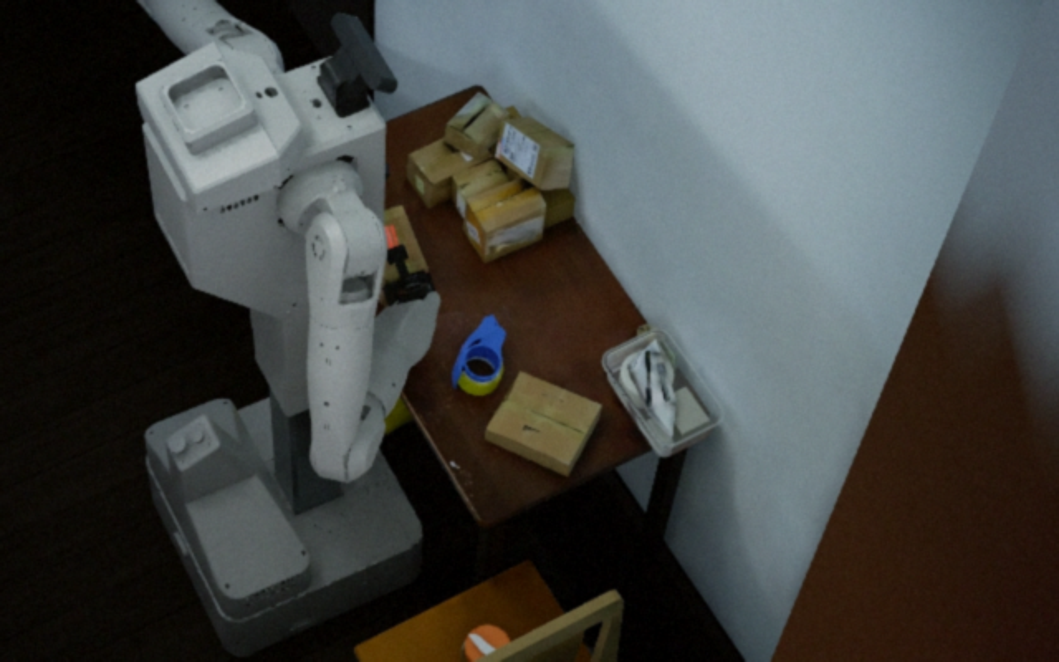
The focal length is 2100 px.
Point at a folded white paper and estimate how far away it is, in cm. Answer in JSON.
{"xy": [666, 416], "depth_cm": 429.8}
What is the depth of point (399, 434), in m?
5.174
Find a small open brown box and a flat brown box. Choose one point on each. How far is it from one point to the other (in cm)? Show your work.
Small open brown box: pixel (485, 126), depth ~ 454.8 cm
Flat brown box: pixel (540, 412), depth ~ 429.5 cm
Gap across the image ~ 62.3 cm
Depth gap = 454.8 - 429.5 = 25.3 cm
Total distance = sqrt(gap across the image**2 + depth gap**2) = sqrt(62.3**2 + 25.3**2) = 67.2 cm
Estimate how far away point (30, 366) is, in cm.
520.6
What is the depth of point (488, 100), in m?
4.584
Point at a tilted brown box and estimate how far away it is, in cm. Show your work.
Location: (541, 146)
Edge pixels: (499, 130), (570, 175)
Size in the image = sqrt((570 - 499)**2 + (175 - 130)**2) = 84 px
Actual size ~ 19.2 cm
Depth = focal length * actual size / size in the image = 2100 * 19.2 / 84 = 480.0 cm
